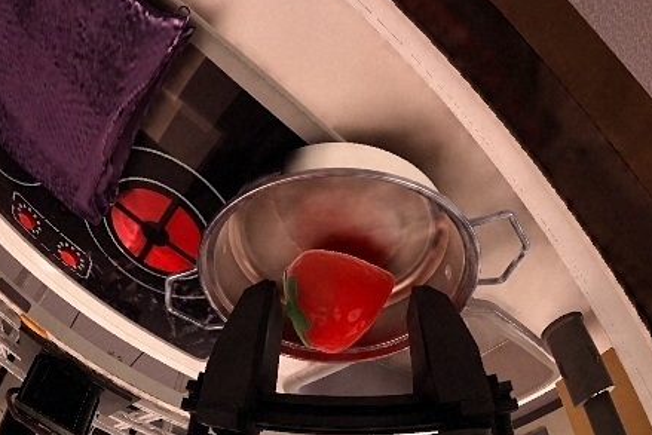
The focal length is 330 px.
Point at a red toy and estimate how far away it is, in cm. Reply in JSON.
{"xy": [340, 291], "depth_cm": 10.9}
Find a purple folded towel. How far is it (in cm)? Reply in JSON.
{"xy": [97, 52], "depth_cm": 8.1}
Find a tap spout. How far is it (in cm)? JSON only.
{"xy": [599, 422], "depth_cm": 12.2}
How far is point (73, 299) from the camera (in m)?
0.173
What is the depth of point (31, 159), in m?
0.099
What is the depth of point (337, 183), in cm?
12.1
